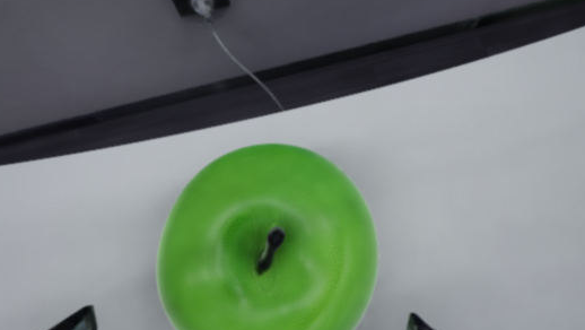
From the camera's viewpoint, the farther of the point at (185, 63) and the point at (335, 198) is the point at (185, 63).
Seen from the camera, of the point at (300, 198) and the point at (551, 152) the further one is the point at (551, 152).
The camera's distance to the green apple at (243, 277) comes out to 0.11 metres.
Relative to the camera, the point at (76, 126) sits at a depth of 0.86 metres.
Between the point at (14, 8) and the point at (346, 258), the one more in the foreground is the point at (346, 258).
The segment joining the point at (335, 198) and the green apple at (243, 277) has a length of 0.04 metres.
